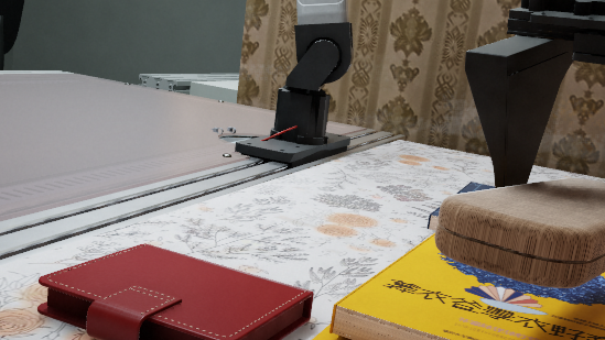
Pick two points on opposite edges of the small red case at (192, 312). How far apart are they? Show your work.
Actual size: about 11.2 cm
Edges: (52, 272), (282, 338)
Apparent size = sqrt((282 - 52)^2 + (338 - 272)^2) = 239 px
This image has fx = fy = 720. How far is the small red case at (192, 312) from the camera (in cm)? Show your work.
Distance from the camera = focal length * actual size / apparent size = 720 * 11.2 / 239 = 33.7 cm
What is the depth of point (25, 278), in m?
0.365
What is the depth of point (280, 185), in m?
0.658
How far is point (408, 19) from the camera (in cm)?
112.3
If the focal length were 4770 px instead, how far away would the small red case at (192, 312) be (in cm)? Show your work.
Distance from the camera = focal length * actual size / apparent size = 4770 * 11.2 / 239 = 223.5 cm
